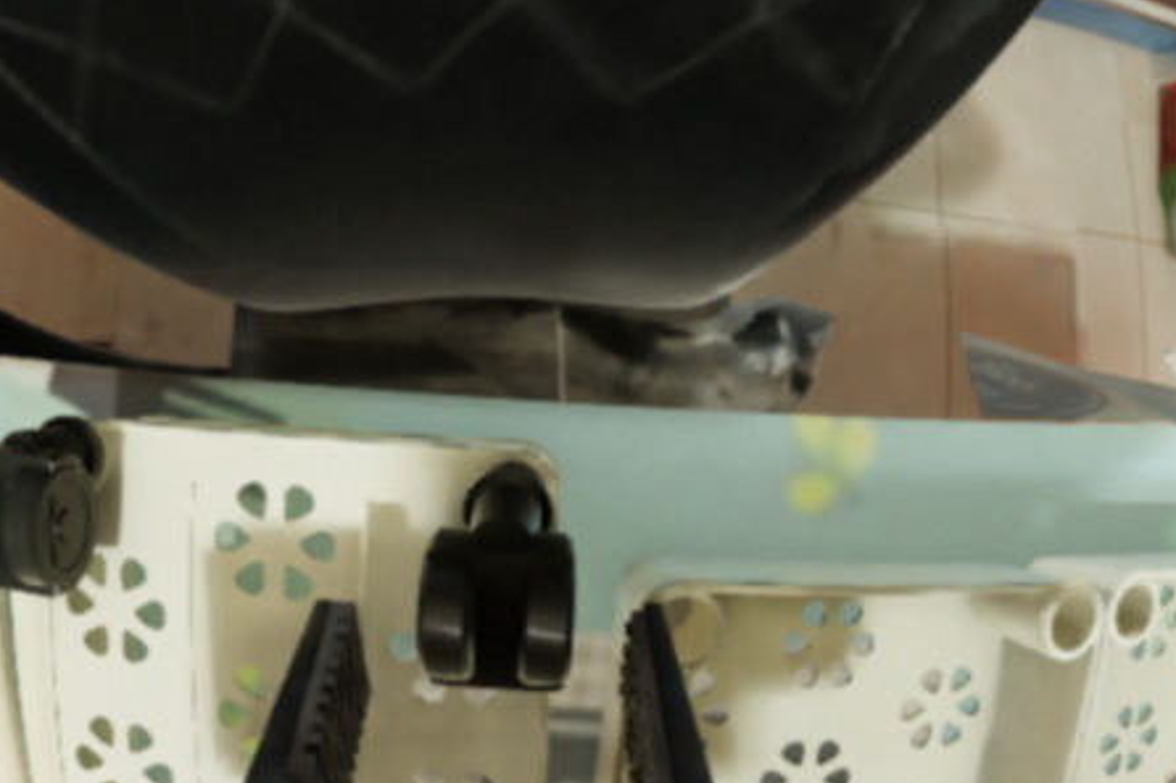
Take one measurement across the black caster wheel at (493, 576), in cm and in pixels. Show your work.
True span ≈ 2.7 cm
Endpoints: (421, 576), (574, 576)
Span in pixels = 574 - 421 = 153 px
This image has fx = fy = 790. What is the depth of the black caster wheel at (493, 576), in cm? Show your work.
Distance = focal length × true span / span in pixels = 790 × 2.7 / 153 = 13.9 cm
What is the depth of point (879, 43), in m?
0.21
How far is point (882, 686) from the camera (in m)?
0.21
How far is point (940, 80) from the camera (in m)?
0.22
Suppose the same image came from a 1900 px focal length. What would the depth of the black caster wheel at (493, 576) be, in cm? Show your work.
Distance = focal length × true span / span in pixels = 1900 × 2.7 / 153 = 33.5 cm
